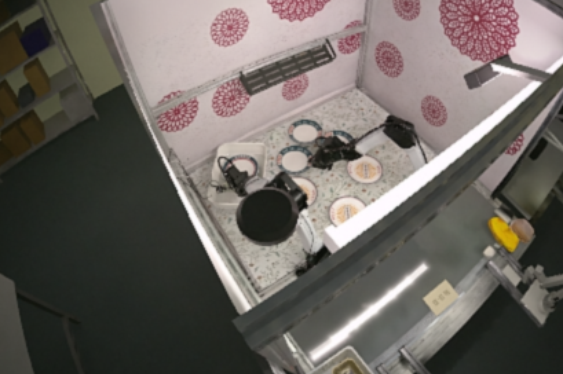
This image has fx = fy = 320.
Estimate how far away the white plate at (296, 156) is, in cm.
160.0
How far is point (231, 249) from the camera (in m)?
1.337
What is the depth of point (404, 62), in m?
1.551
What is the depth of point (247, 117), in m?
1.604
